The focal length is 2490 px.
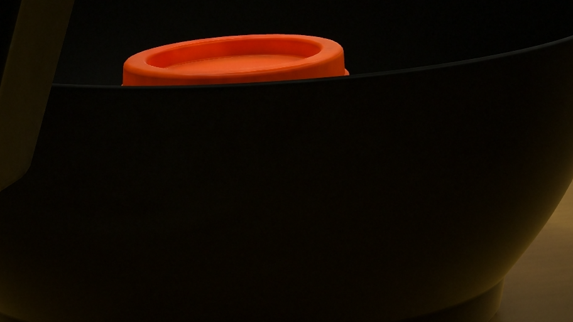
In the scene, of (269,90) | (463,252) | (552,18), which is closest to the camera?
(269,90)

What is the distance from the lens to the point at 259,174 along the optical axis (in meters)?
0.48

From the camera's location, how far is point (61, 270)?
50.3 centimetres

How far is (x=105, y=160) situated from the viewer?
1.582 ft

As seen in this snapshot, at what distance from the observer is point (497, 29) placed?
2.002 ft

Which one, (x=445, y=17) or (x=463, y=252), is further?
(x=445, y=17)

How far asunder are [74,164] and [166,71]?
0.203 feet

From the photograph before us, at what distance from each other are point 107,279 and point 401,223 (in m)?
0.06

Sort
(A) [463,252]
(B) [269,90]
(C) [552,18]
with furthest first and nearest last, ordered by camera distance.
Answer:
(C) [552,18] → (A) [463,252] → (B) [269,90]

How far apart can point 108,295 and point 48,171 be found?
31 mm

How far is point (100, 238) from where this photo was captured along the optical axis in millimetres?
492

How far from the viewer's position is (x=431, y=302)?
0.52 metres

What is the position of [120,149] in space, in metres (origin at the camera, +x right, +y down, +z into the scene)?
(-0.032, -0.002, 0.480)

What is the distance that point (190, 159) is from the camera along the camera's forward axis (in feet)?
1.57

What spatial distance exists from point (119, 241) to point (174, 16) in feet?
0.51

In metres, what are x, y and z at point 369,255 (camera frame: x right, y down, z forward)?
(0.017, 0.019, 0.498)

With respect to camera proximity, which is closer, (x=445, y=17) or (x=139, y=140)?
(x=139, y=140)

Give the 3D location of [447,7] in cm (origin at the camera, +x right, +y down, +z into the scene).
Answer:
(4.0, -3.8, 62.1)

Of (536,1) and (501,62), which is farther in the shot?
(536,1)

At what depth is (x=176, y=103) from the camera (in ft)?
1.56

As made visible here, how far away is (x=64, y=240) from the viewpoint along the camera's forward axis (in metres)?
0.50
